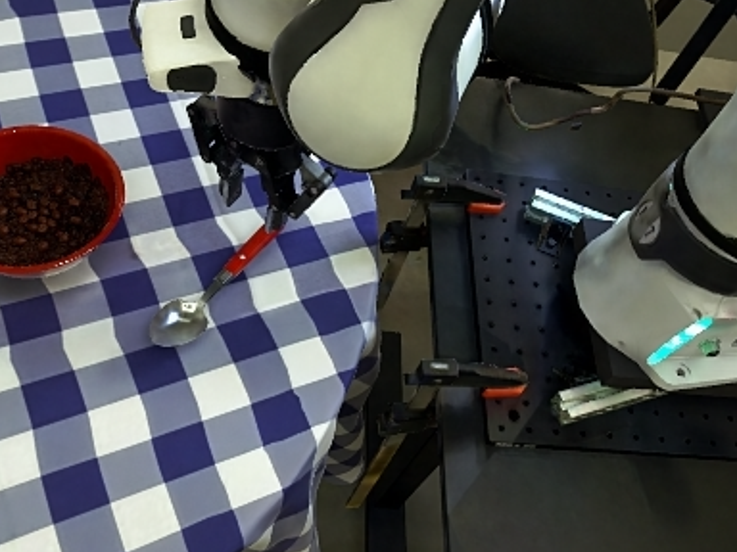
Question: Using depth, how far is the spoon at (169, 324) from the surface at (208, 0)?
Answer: approx. 0.305 metres

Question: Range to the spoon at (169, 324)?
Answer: approx. 0.652 metres

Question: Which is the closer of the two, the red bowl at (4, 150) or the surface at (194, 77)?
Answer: the surface at (194, 77)

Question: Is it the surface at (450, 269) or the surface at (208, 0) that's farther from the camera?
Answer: the surface at (450, 269)

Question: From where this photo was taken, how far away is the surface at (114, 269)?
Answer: approx. 0.680 metres

